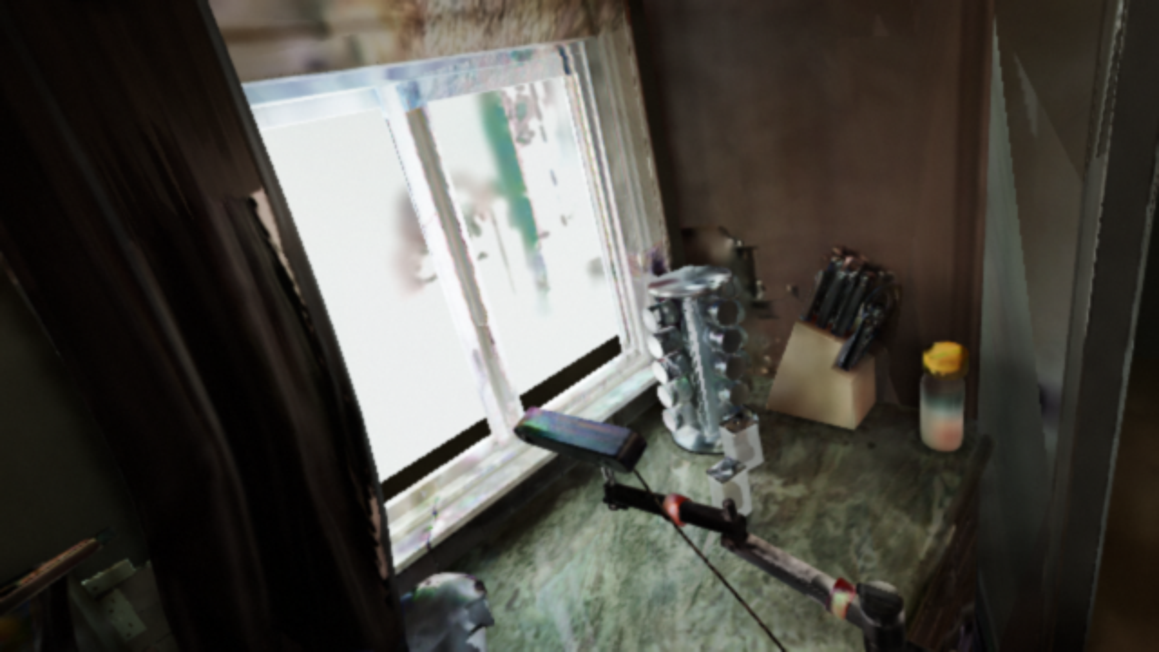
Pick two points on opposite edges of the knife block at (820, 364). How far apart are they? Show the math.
Real size: about 17.8 cm
Opposite edges: (782, 356), (874, 377)
Apparent size = sqrt((874 - 782)^2 + (377 - 356)^2) = 94 px
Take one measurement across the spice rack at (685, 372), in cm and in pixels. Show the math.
Real size: about 37.1 cm
Opposite edges: (687, 266), (712, 454)
Apparent size = sqrt((712 - 687)^2 + (454 - 266)^2) = 190 px
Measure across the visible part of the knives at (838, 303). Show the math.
Real size: about 15.3 cm
Opposite edges: (813, 286), (877, 331)
Apparent size = sqrt((877 - 813)^2 + (331 - 286)^2) = 78 px
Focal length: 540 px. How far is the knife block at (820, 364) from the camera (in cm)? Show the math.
Depth = focal length * real size / apparent size = 540 * 17.8 / 94 = 102.3 cm
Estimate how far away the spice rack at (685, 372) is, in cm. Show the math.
Depth = focal length * real size / apparent size = 540 * 37.1 / 190 = 105.4 cm
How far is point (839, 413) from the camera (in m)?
1.046
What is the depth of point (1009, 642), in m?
1.085
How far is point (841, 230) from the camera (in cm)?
103.1
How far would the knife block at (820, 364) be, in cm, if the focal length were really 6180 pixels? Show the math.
Depth = focal length * real size / apparent size = 6180 * 17.8 / 94 = 1170.3 cm
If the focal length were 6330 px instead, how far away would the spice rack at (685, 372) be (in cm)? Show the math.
Depth = focal length * real size / apparent size = 6330 * 37.1 / 190 = 1236.0 cm
